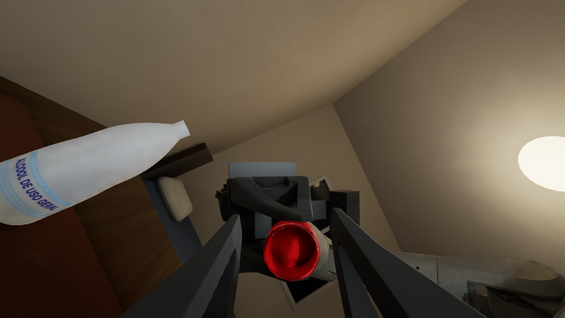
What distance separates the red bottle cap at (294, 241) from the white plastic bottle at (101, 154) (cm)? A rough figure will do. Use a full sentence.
Going straight from the red bottle cap at (294, 241) to the white plastic bottle at (101, 154) covers 29 centimetres.
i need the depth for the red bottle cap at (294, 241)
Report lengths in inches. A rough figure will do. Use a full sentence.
From where the picture was taken, the red bottle cap at (294, 241) is about 6 inches away.
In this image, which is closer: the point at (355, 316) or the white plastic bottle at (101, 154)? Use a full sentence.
For the point at (355, 316) versus the white plastic bottle at (101, 154), closer to the camera is the point at (355, 316).
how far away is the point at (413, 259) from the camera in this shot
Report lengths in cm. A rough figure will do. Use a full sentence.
The estimated depth of the point at (413, 259) from the camera is 55 centimetres.
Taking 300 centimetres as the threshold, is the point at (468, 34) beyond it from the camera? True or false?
False.
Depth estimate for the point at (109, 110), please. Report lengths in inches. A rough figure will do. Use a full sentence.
The depth of the point at (109, 110) is 29 inches.
